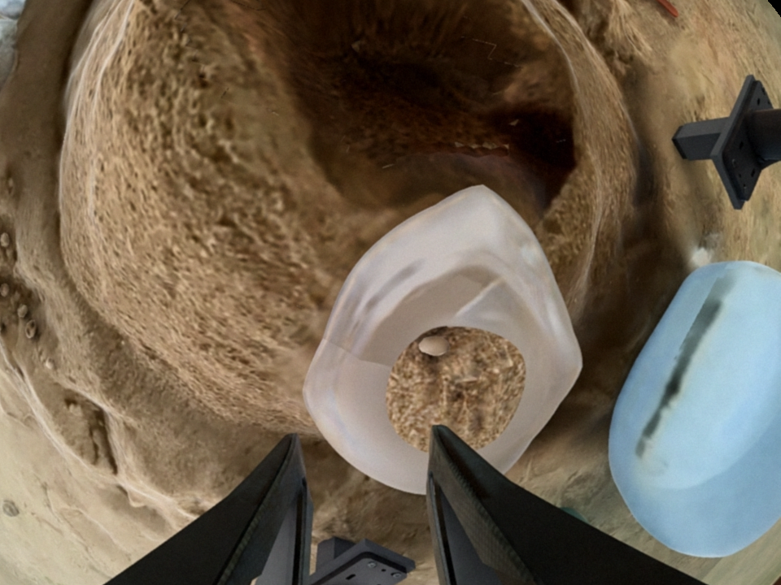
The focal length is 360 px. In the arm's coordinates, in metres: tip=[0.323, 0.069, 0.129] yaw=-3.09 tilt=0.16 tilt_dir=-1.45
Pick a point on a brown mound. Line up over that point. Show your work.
Brown mound: pixel (258, 183)
Spot straight below the gripper: (359, 340)
Gap right in the picture ≈ -0.045 m
Gap up in the picture ≈ 0.082 m
Picture right, in the arm's axes = (cos(yaw), sin(yaw)) = (cos(-3.09), sin(-3.09)) = (-0.999, -0.052)
Picture up, in the arm's axes = (-sin(yaw), cos(yaw)) = (0.052, -0.999)
Move = gap right × picture right + gap up × picture up = -0.045 × (-0.999, -0.052) + 0.082 × (0.052, -0.999) = (0.049, -0.080) m
Goal = tip + move = (0.323, 0.069) + (0.049, -0.080) = (0.372, -0.011) m
Length of the move = √(0.049² + (-0.080)²) = 0.094 m
Already lined up (within 0.02 m)? 0.094 ≥ 0.02, so no
